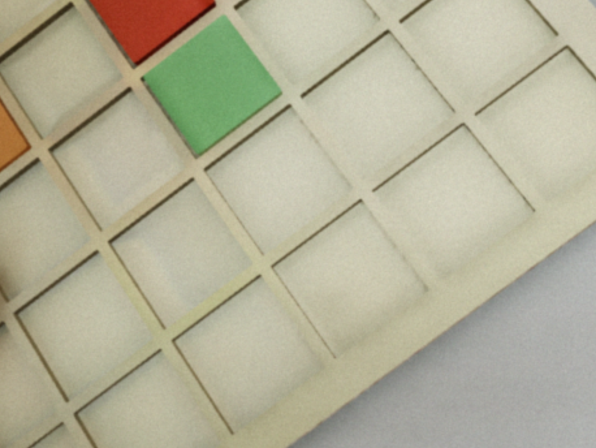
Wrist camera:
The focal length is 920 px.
What's the range from the camera to the red tile at (156, 12) in cm?
About 22.9 centimetres
Please report the distance between the lens and the green tile at (216, 78). Report lengths in cm.
About 22.3 centimetres
I need the actual distance from the green tile at (216, 78) to the red tile at (156, 12), not the on-screen one. Report lengths in cm.
About 2.4 centimetres
Compute the depth of pixel (367, 34) in camera coordinates. Report lengths in cm.
About 21.8 centimetres
